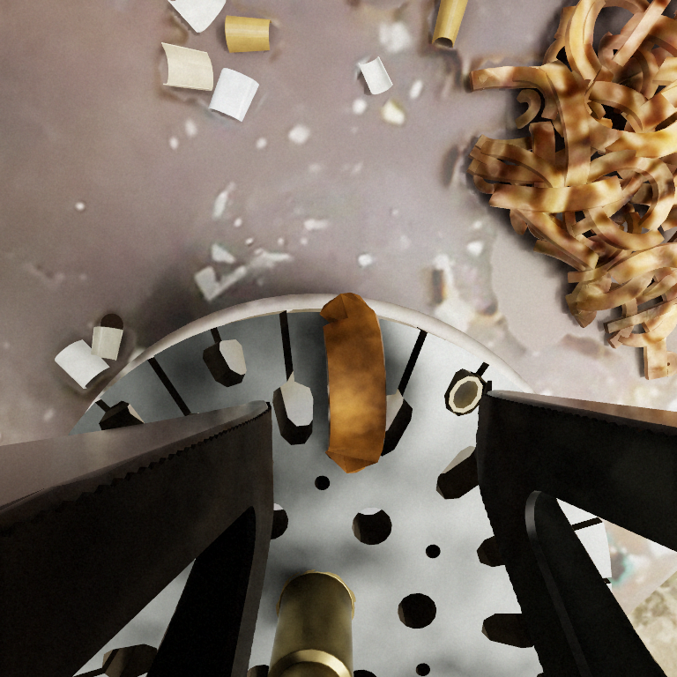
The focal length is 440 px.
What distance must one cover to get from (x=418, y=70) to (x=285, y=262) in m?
0.09

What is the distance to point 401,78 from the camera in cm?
17.4

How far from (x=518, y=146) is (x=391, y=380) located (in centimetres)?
13.0

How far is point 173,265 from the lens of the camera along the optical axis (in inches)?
7.13

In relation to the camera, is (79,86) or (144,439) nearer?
(144,439)

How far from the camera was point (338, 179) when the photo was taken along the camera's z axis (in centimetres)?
17.8

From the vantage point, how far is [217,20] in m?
0.17

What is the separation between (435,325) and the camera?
97mm

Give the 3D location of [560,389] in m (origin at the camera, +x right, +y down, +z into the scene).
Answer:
(0.095, 0.022, 0.187)

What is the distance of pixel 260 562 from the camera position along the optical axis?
56 mm

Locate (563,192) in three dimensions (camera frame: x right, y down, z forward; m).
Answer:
(0.081, -0.053, 0.158)

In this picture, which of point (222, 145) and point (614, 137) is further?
point (222, 145)

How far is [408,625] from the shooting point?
0.09 m

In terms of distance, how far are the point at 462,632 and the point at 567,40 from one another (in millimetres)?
196

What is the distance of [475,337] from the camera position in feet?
0.60

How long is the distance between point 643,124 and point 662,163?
15 mm

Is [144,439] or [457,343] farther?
[457,343]

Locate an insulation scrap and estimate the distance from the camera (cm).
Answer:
(234, 93), 17.0 cm
